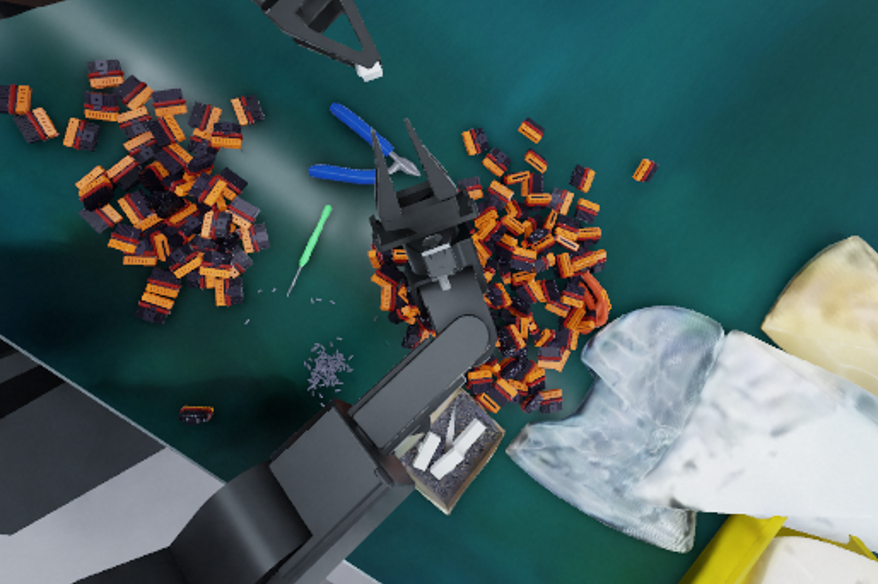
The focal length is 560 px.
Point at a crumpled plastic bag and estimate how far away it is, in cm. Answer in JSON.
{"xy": [680, 352], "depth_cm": 87.2}
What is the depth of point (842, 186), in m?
1.019
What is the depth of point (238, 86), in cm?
72.8
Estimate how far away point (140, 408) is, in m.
0.694
